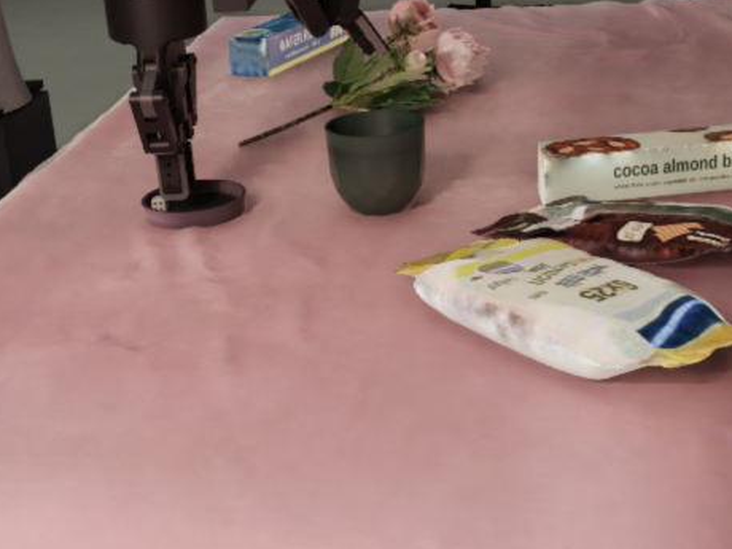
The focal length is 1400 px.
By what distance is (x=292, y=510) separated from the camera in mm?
683

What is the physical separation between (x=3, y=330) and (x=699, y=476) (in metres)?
0.47

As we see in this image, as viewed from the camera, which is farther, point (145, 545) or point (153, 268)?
point (153, 268)

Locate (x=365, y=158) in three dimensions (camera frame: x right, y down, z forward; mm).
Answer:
(-1, -87, 1039)

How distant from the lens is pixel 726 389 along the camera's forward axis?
2.515 ft

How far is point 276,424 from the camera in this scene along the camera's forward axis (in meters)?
0.77

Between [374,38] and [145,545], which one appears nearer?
[145,545]

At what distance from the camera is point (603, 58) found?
1.50m

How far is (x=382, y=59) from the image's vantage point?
134.5 centimetres

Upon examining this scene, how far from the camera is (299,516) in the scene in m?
0.68

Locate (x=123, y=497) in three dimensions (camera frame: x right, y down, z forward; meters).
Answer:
(-0.122, 0.112, 0.707)

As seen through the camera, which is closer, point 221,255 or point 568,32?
point 221,255

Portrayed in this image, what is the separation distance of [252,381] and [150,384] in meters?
0.06

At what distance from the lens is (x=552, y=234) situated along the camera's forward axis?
95.6cm

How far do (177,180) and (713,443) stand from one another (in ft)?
1.68

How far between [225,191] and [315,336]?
30.1 centimetres

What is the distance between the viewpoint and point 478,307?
835 millimetres
